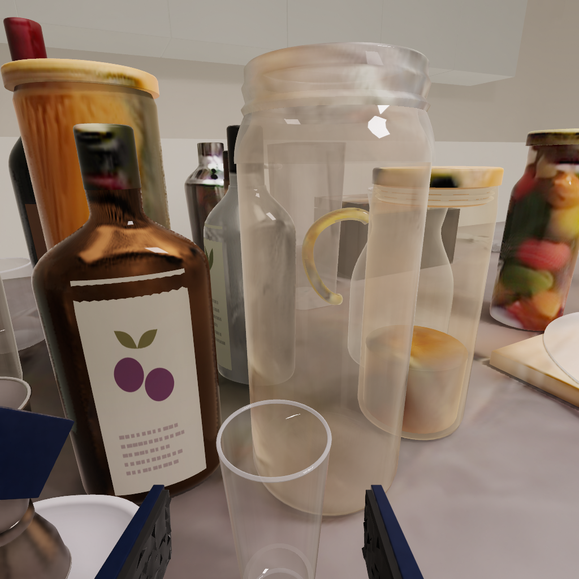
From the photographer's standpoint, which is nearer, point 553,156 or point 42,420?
point 42,420

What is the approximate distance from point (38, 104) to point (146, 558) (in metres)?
0.263

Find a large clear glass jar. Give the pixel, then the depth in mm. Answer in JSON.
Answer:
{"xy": [304, 235], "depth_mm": 174}

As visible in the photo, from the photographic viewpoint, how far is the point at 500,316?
49.5cm

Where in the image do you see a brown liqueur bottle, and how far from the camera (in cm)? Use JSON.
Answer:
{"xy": [137, 291], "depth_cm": 19.6}

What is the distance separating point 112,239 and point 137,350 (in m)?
0.061

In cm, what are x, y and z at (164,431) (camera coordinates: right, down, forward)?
(-7.6, 8.7, 22.7)

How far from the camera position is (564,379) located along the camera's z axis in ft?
1.131

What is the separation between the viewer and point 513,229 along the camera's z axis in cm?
46.3

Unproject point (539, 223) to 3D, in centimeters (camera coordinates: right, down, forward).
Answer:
(29.1, -7.7, 43.6)

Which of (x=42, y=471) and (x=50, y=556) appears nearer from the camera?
(x=42, y=471)

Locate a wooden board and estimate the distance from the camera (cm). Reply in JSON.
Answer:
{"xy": [543, 374], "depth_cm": 35.3}

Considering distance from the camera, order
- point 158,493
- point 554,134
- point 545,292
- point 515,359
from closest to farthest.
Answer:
point 158,493 < point 515,359 < point 554,134 < point 545,292

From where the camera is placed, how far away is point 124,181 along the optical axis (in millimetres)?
195

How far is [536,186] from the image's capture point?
0.432 metres

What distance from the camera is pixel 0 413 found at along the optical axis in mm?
115

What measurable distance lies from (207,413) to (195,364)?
0.039m

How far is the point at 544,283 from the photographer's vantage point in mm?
452

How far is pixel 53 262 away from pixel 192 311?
0.244ft

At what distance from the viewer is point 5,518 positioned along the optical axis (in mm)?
138
